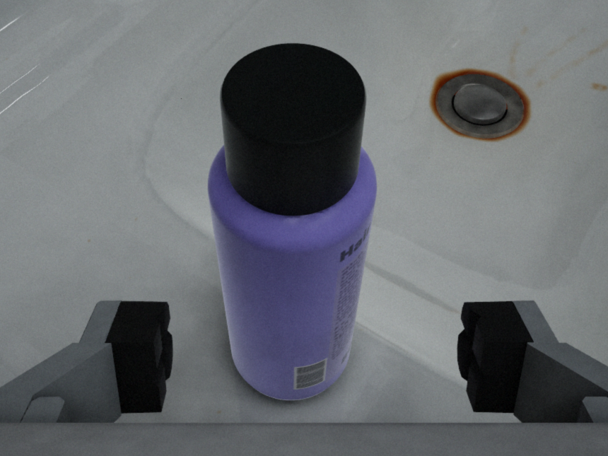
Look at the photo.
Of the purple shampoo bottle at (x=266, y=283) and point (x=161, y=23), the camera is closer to the purple shampoo bottle at (x=266, y=283).
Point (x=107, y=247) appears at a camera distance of 0.26 m.
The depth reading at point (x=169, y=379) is 0.23 m.
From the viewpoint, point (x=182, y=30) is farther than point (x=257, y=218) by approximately 0.19 m.
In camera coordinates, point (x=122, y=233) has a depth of 0.27 m.
